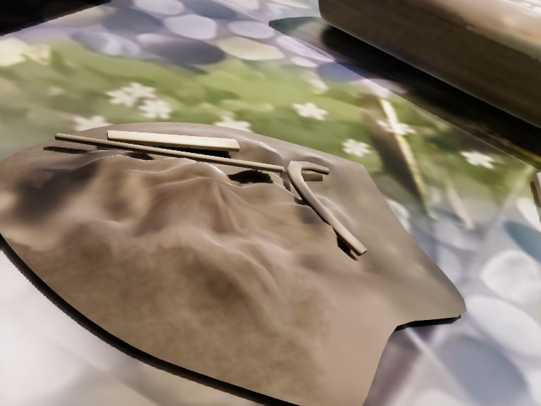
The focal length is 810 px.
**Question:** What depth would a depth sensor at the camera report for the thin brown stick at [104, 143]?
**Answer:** 15.9 inches

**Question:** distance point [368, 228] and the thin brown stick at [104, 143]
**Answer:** 5.4 inches

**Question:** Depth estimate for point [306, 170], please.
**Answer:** 17.5 inches

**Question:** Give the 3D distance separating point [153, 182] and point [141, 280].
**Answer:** 2.5 inches

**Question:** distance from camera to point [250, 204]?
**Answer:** 15.2 inches

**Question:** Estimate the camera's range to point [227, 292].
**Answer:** 13.0 inches

